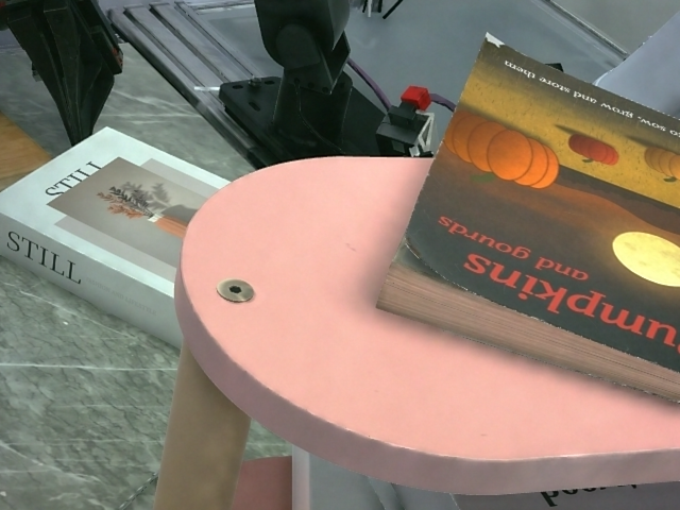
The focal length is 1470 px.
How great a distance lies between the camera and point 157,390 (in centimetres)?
101.6

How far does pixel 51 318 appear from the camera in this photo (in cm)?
105.8

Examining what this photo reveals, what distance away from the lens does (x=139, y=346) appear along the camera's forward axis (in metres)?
1.05

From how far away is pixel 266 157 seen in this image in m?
1.30

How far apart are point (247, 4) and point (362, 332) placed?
110.4cm

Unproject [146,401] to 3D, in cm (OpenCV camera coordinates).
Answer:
(-13.3, 10.0, 100.5)

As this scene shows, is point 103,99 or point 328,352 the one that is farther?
point 103,99

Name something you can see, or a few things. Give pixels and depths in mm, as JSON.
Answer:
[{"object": "book", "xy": [532, 174], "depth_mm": 583}, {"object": "pink shelf", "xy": [506, 419], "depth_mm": 480}]

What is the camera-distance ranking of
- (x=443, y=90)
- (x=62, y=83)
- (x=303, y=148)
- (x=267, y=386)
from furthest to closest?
(x=443, y=90) > (x=303, y=148) > (x=62, y=83) > (x=267, y=386)

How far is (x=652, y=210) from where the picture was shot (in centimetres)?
58.5

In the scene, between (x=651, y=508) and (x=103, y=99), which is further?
(x=103, y=99)

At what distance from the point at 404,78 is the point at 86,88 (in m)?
0.39

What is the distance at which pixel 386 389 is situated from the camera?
1.573 ft

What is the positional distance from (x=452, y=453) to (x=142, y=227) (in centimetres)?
67.5

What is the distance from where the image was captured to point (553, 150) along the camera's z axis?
0.60 metres

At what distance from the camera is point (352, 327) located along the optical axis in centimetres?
50.3

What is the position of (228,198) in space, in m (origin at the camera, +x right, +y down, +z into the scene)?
(-0.042, -0.022, 0.554)

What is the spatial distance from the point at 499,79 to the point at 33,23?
0.64 metres
